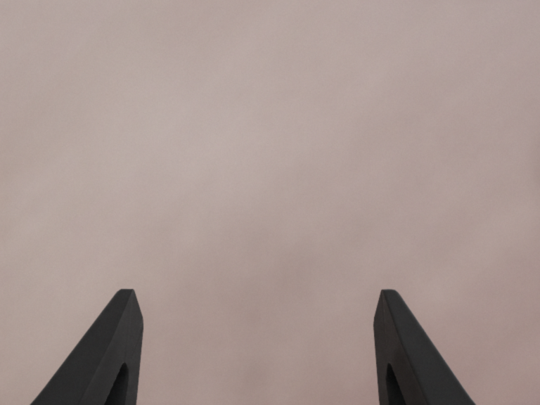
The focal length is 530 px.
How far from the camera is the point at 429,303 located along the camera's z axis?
20.4cm

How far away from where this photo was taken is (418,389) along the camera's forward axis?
8.8 centimetres

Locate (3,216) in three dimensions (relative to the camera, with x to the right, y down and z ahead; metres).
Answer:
(-0.098, 0.005, 0.195)

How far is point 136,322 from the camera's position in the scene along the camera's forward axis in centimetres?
11.7

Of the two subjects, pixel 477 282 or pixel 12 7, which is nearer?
pixel 12 7

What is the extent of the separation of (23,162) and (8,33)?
45mm

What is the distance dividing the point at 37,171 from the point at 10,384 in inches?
3.42

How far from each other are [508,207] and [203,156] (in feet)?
0.375

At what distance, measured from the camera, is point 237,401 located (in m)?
0.211

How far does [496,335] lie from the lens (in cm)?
20.7

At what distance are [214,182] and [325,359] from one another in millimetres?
82

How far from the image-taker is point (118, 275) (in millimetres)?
200

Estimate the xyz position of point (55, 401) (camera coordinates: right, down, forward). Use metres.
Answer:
(-0.034, 0.032, 0.084)

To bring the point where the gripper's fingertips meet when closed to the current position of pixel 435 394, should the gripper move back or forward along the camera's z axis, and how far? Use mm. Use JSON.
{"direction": "back", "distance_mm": 34}

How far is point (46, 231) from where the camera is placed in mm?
196

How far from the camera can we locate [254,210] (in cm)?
19.6

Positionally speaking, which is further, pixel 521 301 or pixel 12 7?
pixel 521 301

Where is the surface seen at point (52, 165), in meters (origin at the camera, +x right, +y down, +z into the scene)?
(-0.079, -0.013, 0.191)

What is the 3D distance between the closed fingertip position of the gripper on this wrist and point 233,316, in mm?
88

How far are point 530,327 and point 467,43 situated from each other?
0.366ft

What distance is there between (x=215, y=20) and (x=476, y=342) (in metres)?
0.156

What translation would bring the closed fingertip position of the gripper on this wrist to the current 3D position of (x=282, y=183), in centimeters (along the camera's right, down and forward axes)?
(0.7, -3.0, 7.4)

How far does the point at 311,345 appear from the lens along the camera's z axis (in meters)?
0.207

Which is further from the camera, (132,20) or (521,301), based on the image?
(521,301)

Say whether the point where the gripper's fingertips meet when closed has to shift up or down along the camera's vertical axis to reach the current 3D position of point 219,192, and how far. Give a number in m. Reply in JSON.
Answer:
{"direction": "up", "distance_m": 0.027}
